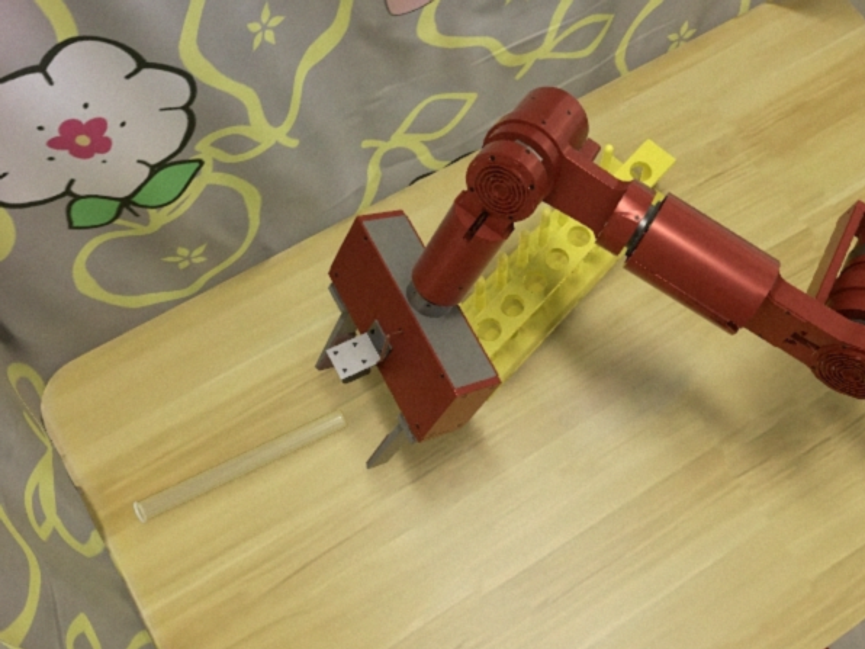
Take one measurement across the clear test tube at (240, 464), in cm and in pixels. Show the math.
Real size ≈ 19.7 cm
Edges: (136, 513), (344, 416)
Size in the image = √((344 - 136)² + (513 - 416)²) = 230 px
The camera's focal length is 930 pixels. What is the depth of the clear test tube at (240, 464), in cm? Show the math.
Depth = focal length × real size / size in the image = 930 × 19.7 / 230 = 79.7 cm
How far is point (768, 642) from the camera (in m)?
0.832
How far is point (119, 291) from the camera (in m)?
0.849
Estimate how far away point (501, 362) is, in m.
0.896
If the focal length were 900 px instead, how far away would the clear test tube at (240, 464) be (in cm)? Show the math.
Depth = focal length × real size / size in the image = 900 × 19.7 / 230 = 77.1 cm
